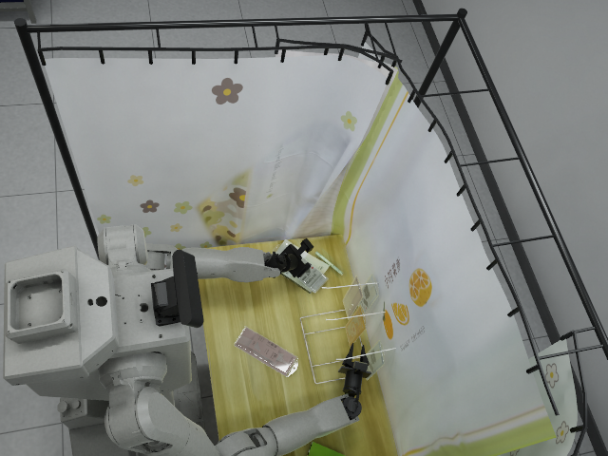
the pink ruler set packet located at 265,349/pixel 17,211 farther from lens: pixel 17,211
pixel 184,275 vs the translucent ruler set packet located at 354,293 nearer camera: pixel 184,275
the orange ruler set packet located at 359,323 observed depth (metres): 1.97
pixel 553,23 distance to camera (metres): 2.86
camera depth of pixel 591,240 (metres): 2.77
